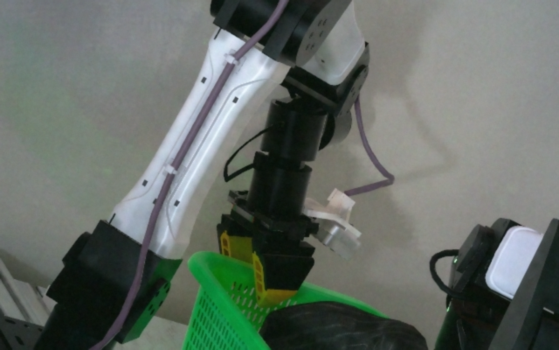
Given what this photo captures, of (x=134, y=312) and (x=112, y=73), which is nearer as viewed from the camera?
(x=134, y=312)

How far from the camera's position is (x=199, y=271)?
77.74 inches

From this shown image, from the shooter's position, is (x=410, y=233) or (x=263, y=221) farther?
(x=410, y=233)

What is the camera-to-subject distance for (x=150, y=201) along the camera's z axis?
175.7 cm

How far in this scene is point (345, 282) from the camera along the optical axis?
2.29 metres

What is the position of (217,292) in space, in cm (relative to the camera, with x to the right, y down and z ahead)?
(-5.9, 11.1, 193.9)

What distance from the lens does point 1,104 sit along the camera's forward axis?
79.20 inches

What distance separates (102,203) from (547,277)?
79.5cm

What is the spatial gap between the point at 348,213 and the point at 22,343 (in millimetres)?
421

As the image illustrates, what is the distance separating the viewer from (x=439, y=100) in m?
2.23

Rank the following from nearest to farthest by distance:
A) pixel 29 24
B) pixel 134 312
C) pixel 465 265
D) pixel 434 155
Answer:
pixel 465 265, pixel 134 312, pixel 29 24, pixel 434 155

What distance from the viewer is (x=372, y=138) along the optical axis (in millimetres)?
2214

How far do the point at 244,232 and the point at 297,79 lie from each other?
0.567ft

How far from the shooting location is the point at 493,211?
2.33m

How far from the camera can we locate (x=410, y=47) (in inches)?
85.91

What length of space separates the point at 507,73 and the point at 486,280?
667 millimetres

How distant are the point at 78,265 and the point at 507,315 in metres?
0.47

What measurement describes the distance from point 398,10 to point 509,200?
11.82 inches

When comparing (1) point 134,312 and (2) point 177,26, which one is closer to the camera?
(1) point 134,312

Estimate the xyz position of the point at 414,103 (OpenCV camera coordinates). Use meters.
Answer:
(0.145, -0.077, 2.217)

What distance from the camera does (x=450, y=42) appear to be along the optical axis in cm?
220.0

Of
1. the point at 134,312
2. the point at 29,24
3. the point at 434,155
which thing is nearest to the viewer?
the point at 134,312

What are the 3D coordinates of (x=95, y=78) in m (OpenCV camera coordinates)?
(-0.183, -0.096, 2.042)
